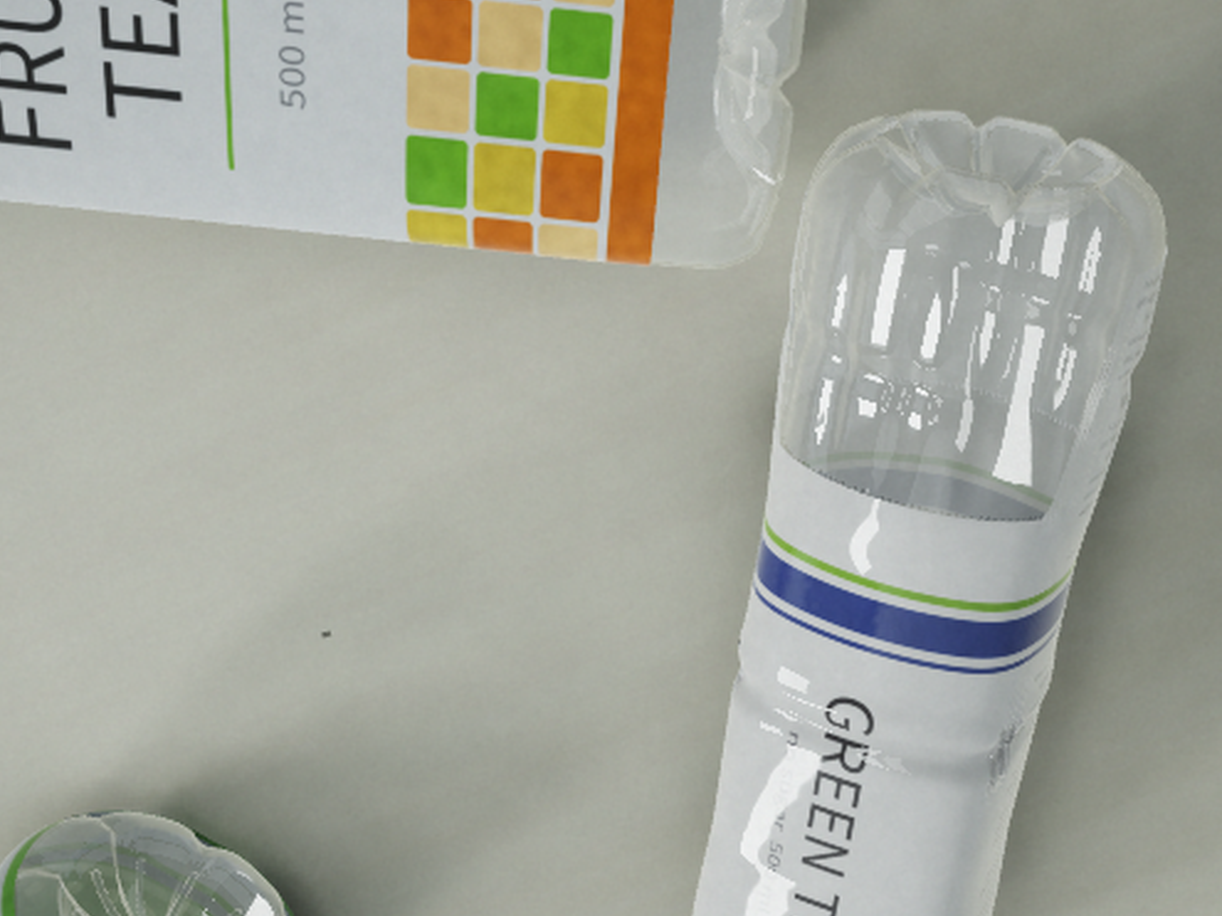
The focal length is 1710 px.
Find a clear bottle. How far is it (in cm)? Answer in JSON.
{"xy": [976, 253], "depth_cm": 26.4}
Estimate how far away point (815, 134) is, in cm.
31.5
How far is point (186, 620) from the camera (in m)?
0.36
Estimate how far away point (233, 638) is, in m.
0.36
